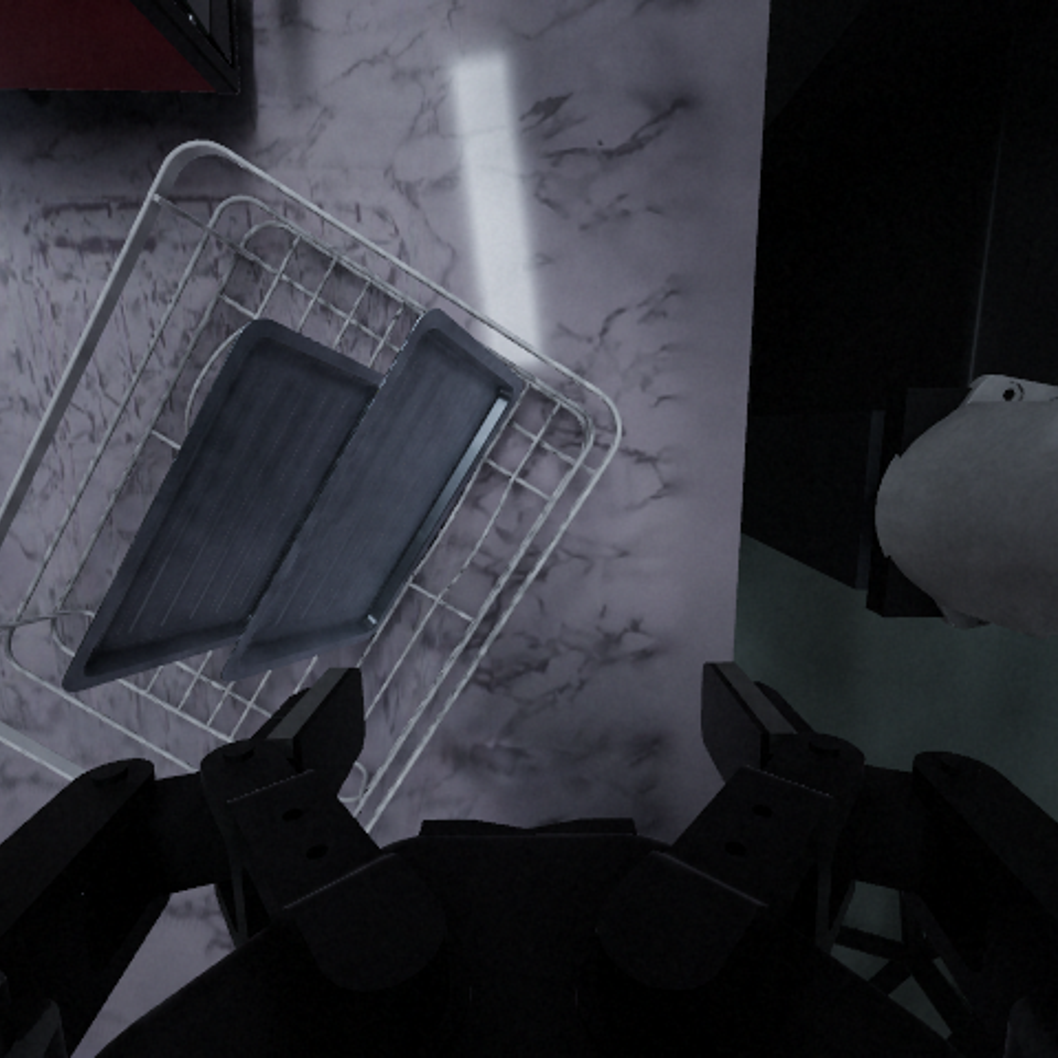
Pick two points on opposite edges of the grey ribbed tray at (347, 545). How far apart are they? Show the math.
Actual span ≈ 22.5 cm
Edge pixels: (283, 665), (478, 341)
Span in pixels = √((478 - 283)² + (665 - 341)²) = 378 px
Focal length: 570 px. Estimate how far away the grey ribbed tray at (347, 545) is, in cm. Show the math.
Depth = focal length × actual span / span in pixels = 570 × 22.5 / 378 = 33.9 cm
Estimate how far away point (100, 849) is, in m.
0.081
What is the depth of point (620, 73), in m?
0.393
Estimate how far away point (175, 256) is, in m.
0.416
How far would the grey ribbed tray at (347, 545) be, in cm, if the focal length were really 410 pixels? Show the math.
Depth = focal length × actual span / span in pixels = 410 × 22.5 / 378 = 24.4 cm
